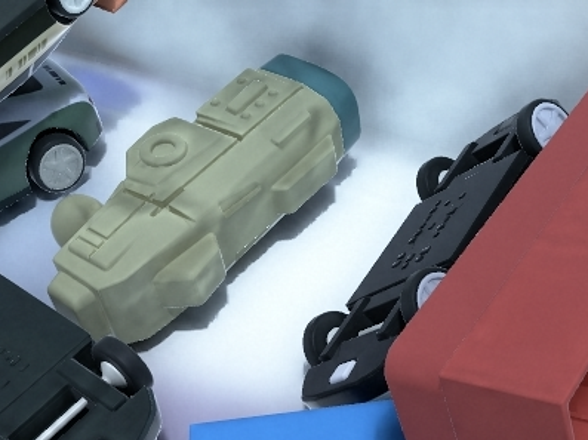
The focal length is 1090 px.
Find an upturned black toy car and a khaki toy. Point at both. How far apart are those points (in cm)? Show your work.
Upturned black toy car: at (24, 406), depth ≈ 14.7 cm
Khaki toy: at (249, 141), depth ≈ 17.2 cm
Difference in the image plane ≈ 4.8 cm
Depth difference = 17.2 − 14.7 = 2.5 cm
Distance = √(difference in the image plane² + depth difference²) = √(4.8² + 2.5²) = 5.4 cm
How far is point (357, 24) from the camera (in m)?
0.183
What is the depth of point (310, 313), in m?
0.173
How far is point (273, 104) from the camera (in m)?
0.177
